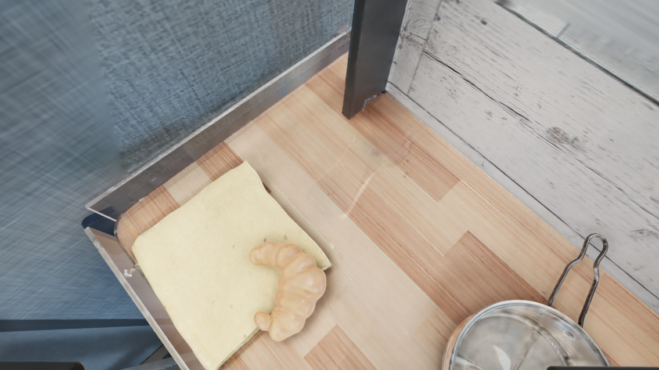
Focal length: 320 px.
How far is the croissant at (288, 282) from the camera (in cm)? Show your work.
True size: about 5.7 cm
Endpoints: (285, 243), (292, 334)
Size in pixels = sqrt((292 - 285)^2 + (334 - 243)^2) = 91 px
Distance from the camera = focal length * true size / size in pixels = 320 * 5.7 / 91 = 20.0 cm
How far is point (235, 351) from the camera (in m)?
0.208
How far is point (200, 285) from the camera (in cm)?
21.8
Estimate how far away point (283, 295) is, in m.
0.204
